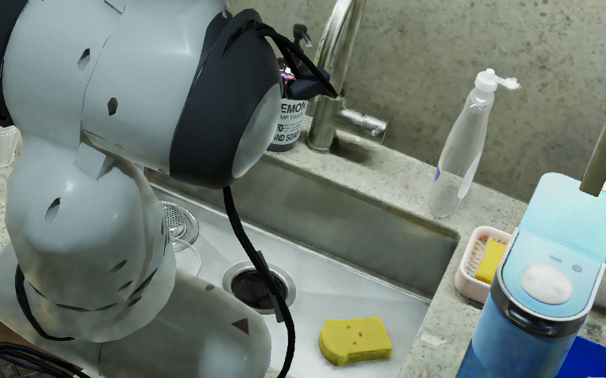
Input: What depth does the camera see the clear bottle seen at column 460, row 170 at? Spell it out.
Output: one hundred ninety-four centimetres
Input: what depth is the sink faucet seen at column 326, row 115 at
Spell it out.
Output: two hundred three centimetres
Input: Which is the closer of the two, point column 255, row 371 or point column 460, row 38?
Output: point column 255, row 371
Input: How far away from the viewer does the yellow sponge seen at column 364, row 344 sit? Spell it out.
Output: one hundred ninety-seven centimetres
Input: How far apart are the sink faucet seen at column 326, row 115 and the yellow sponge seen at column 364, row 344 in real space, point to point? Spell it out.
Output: thirty-five centimetres
